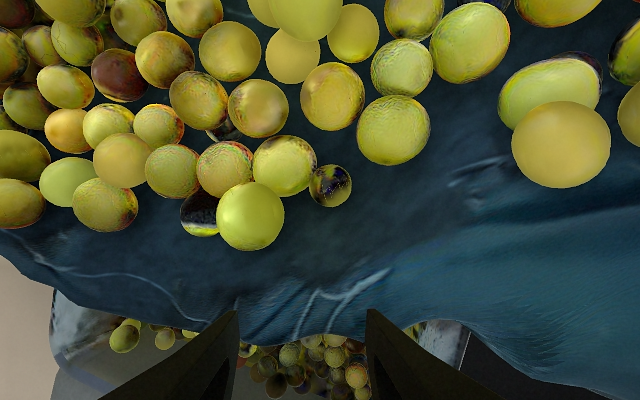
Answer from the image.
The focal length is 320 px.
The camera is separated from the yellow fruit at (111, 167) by 18.2cm.
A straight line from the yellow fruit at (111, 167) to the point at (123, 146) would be 1.4cm long.
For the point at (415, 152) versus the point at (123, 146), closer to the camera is the point at (415, 152).
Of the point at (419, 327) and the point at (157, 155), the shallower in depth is the point at (157, 155).
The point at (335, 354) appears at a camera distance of 36.4cm.
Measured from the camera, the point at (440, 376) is 6.4cm away.
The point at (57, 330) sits 37.7cm from the camera.
